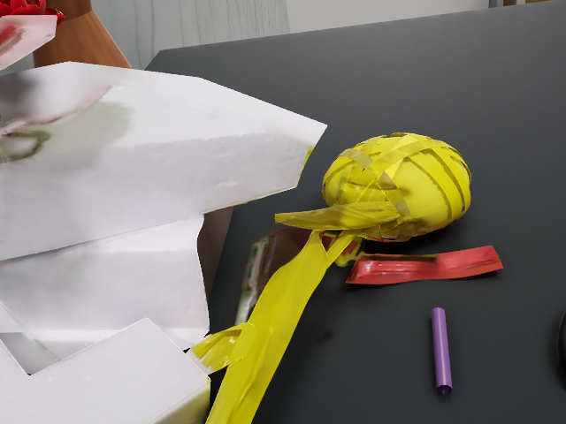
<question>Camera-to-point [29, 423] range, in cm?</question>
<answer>19.2 cm</answer>
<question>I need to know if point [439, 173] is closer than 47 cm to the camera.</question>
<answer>Yes</answer>
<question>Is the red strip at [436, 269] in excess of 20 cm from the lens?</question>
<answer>Yes</answer>
